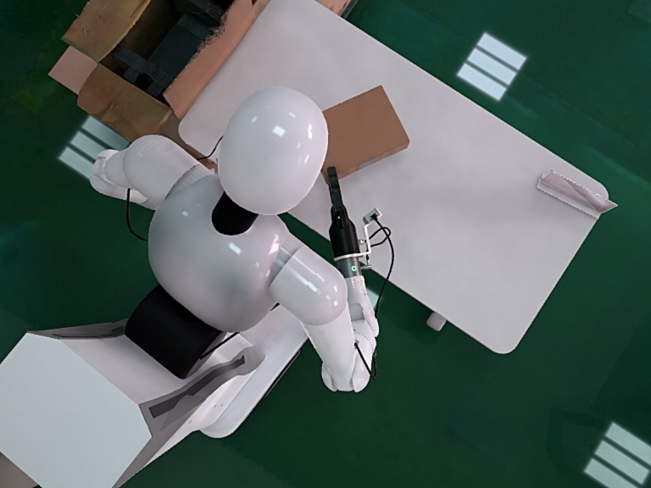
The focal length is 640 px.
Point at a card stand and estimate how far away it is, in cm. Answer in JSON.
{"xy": [594, 207], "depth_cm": 184.3}
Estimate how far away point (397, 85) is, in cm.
192.3
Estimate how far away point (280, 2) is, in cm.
196.3
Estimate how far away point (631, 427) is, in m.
2.45
